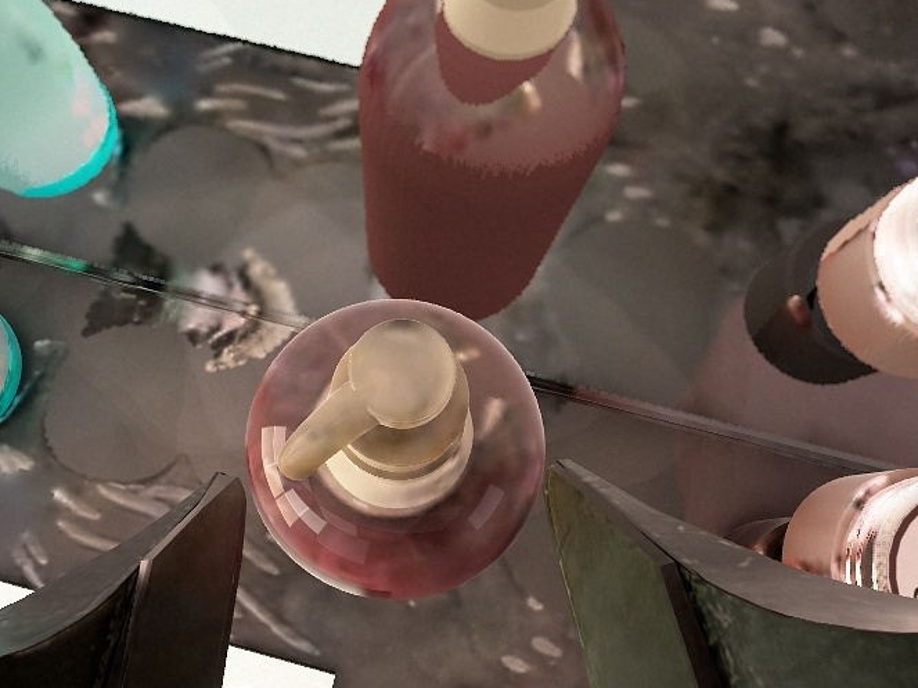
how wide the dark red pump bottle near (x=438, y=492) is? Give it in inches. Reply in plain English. The real width of the dark red pump bottle near (x=438, y=492) is roughly 3.6 inches.
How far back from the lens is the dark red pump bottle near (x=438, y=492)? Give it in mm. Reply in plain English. From where the picture was taken, the dark red pump bottle near (x=438, y=492) is about 169 millimetres away.
